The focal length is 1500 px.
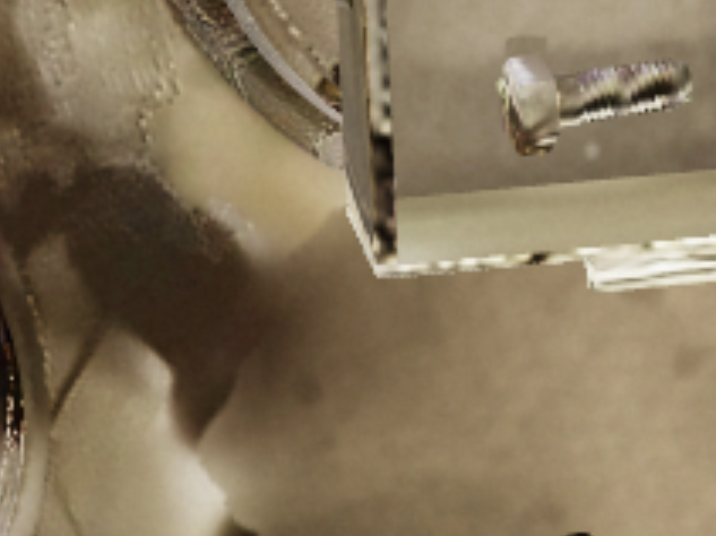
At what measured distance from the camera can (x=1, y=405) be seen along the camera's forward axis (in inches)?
47.62

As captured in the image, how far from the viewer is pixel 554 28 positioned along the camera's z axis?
28.5 centimetres

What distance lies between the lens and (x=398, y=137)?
28.7 centimetres

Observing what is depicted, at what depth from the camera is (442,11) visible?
0.283 meters

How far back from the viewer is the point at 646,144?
291 mm

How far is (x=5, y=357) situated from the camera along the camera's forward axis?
1214 millimetres

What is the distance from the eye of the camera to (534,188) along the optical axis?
11.23 inches

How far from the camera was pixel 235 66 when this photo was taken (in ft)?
3.842

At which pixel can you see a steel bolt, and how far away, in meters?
(575, 100), 0.275 meters
